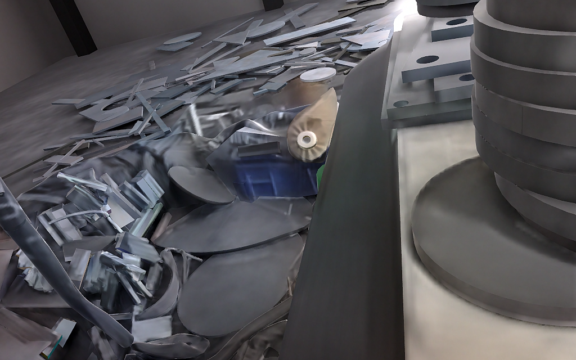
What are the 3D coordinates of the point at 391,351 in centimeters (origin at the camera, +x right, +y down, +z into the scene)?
(3.4, 5.6, 14.2)

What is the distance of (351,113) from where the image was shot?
33.2 centimetres

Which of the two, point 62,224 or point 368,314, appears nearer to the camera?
point 368,314

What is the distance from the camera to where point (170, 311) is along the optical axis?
1.316 meters

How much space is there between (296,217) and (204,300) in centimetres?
42.5

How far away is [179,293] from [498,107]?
1357 millimetres

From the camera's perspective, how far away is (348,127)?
1.022 feet

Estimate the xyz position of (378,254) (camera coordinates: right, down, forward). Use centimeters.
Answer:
(3.9, 3.2, 18.6)

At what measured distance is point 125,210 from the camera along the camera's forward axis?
4.748ft

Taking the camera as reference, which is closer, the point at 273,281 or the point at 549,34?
the point at 549,34

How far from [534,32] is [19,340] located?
4.227 feet

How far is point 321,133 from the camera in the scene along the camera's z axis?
138.9cm

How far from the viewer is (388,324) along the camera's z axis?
153mm

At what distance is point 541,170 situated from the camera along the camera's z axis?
0.108 m

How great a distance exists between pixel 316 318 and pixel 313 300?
10 mm

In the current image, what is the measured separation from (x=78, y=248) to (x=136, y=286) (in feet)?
0.643

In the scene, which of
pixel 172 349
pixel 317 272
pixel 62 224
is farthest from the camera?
pixel 62 224

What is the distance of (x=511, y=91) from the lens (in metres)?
0.107

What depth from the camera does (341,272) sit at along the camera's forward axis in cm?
18.7

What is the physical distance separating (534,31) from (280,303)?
115.8 centimetres

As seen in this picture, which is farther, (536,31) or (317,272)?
(317,272)

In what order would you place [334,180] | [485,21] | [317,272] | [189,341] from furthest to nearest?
[189,341]
[334,180]
[317,272]
[485,21]

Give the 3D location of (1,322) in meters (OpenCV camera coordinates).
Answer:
(-0.746, 0.370, 1.132)
